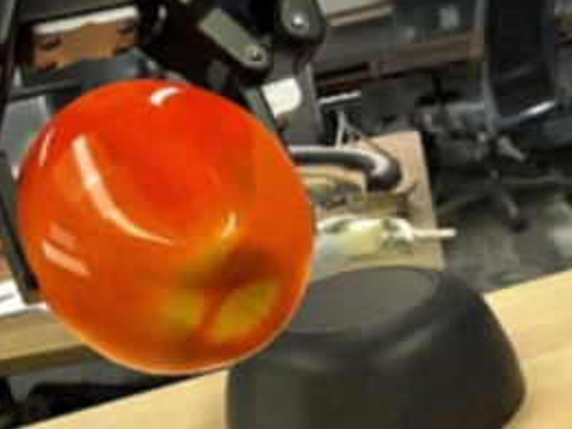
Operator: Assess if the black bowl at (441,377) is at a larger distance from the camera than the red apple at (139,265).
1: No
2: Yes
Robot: 2
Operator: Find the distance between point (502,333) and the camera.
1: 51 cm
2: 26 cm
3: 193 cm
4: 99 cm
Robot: 1
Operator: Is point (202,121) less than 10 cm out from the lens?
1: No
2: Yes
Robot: 1
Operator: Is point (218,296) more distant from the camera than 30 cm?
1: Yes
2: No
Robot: 2
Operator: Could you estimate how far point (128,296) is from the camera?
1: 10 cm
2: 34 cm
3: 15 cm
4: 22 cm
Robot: 4
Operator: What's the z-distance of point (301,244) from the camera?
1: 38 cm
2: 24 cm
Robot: 2
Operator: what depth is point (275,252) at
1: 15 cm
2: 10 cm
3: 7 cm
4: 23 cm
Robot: 4
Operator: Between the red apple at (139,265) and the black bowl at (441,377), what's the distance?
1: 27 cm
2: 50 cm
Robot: 1
